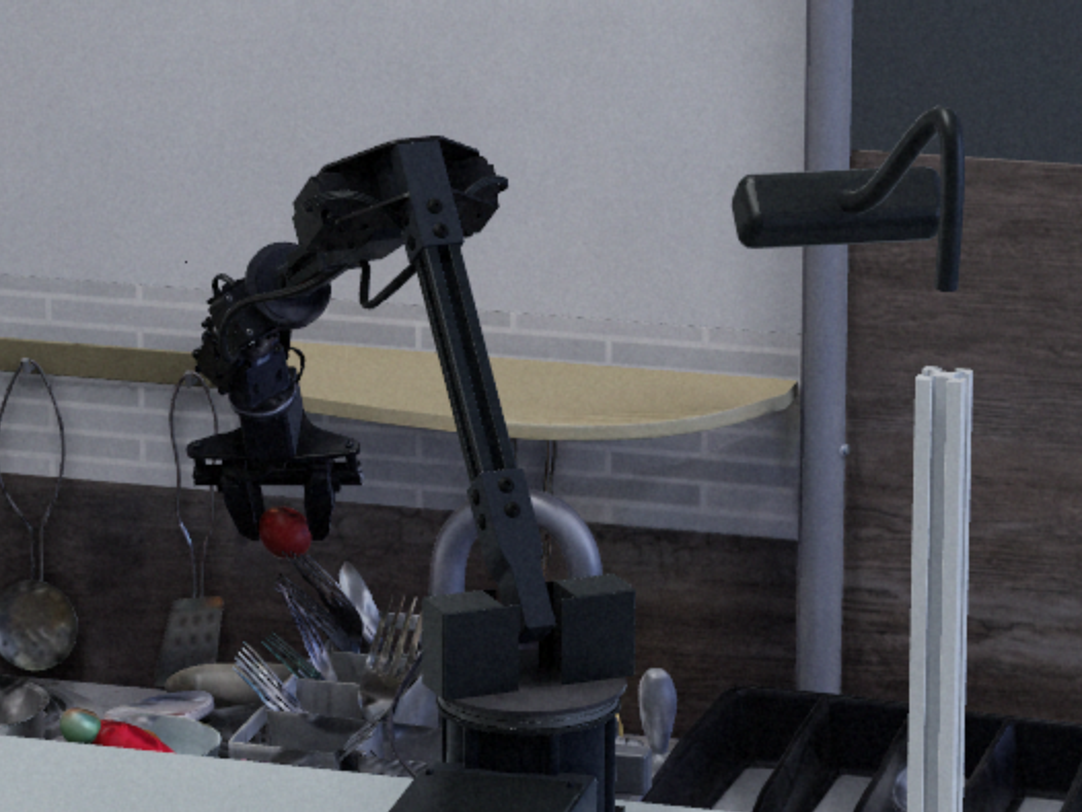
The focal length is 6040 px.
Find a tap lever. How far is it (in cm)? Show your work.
Pixel: (661, 687)
Endpoints: (657, 668), (657, 754)
Size in pixels = 754 − 668 = 86 px
Real size ≈ 5.3 cm
Distance from the camera = focal length × real size ÷ size in pixels = 6040 × 5.3 ÷ 86 = 372.2 cm
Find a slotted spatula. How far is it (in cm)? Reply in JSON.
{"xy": [188, 619], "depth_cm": 382.7}
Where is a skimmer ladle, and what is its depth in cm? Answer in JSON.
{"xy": [27, 609], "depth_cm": 386.2}
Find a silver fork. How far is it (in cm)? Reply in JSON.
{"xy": [377, 693], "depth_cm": 348.8}
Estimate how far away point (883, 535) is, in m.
3.677
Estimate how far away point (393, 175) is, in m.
3.184
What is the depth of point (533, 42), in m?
3.651
